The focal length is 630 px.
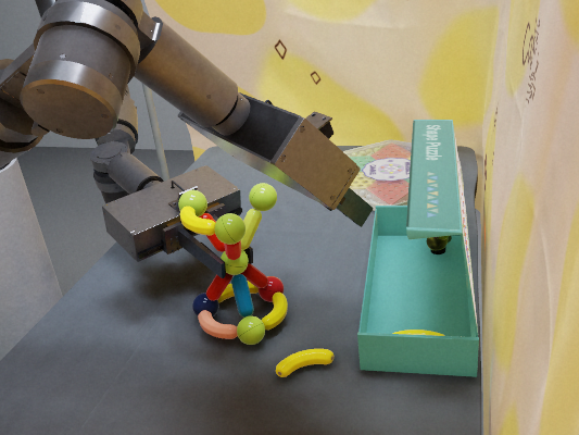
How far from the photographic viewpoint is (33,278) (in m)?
1.08

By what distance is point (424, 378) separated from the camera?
68.4 centimetres

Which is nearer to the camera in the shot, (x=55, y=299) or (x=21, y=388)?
(x=21, y=388)

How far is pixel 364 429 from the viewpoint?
63.1 centimetres

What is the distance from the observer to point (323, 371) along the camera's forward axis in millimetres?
712

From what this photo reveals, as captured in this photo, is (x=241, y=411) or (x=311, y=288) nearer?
(x=241, y=411)

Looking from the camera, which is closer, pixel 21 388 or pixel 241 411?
pixel 241 411

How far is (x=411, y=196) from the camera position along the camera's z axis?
0.67 m

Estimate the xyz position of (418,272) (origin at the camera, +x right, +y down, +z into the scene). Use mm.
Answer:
(179, 76, 864)

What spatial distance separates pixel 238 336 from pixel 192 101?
1.158 feet

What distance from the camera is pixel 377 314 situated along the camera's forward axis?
0.79 metres

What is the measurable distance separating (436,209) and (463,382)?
0.19 m

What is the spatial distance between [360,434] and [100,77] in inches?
16.78

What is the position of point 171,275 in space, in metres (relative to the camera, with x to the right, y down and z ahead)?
(-0.174, 0.086, 0.929)

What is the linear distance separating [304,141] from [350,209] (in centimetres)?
15.2

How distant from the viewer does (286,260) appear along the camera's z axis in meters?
0.93

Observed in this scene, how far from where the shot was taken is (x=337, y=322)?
31.05 inches

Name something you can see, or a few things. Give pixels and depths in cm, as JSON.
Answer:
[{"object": "yellow curved stick", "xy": [284, 370], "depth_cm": 70.0}, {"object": "green ball", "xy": [249, 328], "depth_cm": 74.6}, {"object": "navy ball", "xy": [211, 306], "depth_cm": 80.7}, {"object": "green puzzle box", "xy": [422, 295], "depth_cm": 81.7}, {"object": "straight stick", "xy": [244, 294], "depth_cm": 76.1}]
